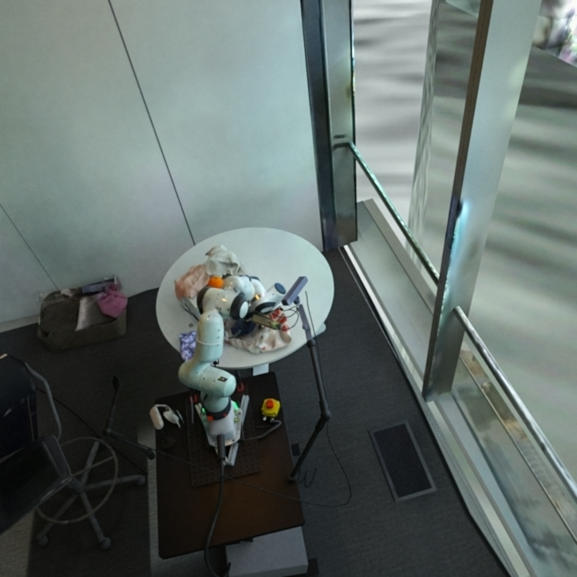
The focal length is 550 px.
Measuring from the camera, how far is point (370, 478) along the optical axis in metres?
3.092

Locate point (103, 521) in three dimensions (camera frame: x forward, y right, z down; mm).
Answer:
(3100, -1035, 1308)

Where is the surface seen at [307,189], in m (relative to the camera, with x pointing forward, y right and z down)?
(3.754, 0.127, -0.675)

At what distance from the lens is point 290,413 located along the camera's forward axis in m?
3.399

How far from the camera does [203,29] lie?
2833 mm

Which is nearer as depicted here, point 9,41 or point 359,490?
point 9,41

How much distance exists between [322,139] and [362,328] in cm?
127.0

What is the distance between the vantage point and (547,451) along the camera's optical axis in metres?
2.167

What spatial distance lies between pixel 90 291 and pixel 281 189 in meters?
1.523

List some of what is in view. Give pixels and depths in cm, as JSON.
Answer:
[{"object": "light grey cloth", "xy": [222, 258], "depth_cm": 293.8}, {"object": "stop switch", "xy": [270, 405], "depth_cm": 253.0}, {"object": "tall chair", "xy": [25, 482], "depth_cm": 260.1}, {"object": "pink cloth", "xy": [197, 280], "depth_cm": 291.2}]

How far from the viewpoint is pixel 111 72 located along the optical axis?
290.7 cm

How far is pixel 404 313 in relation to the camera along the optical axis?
12.375ft

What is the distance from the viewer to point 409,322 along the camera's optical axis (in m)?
3.718

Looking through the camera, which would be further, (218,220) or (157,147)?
(218,220)

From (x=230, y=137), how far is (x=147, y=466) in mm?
2029

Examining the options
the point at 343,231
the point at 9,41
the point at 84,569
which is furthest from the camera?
the point at 343,231

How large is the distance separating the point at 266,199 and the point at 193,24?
1241 mm

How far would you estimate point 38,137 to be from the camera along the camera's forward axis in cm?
310.0
